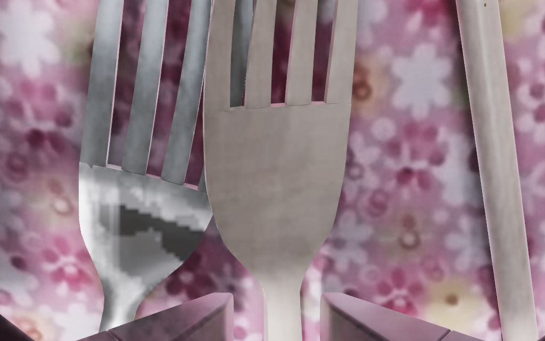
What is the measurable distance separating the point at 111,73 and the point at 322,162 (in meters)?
0.04

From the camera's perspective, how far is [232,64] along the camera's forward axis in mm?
73

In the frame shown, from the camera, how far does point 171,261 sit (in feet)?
0.29

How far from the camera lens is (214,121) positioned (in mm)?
71

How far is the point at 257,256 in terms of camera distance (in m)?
0.08

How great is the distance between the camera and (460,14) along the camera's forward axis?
0.07 metres

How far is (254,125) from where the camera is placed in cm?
7.4

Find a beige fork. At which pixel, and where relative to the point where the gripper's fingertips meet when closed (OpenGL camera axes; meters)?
(277, 219), offset (0.000, 0.021, 0.007)

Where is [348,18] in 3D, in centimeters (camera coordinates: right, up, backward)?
(1.2, 2.4, -6.9)

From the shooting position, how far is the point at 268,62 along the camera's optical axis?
7.1cm

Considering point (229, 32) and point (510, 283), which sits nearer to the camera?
point (229, 32)

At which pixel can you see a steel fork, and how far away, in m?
(122, 244), 0.087 m

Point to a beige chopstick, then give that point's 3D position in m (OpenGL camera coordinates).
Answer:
(488,70), at (0.037, 0.017, -0.075)

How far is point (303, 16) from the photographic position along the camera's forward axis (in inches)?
2.68

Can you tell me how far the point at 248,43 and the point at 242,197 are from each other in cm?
2.6

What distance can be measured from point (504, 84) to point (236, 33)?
0.05m

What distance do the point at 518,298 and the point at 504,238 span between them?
0.045ft

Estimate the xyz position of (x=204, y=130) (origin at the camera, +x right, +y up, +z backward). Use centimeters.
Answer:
(-1.1, 0.6, -7.1)
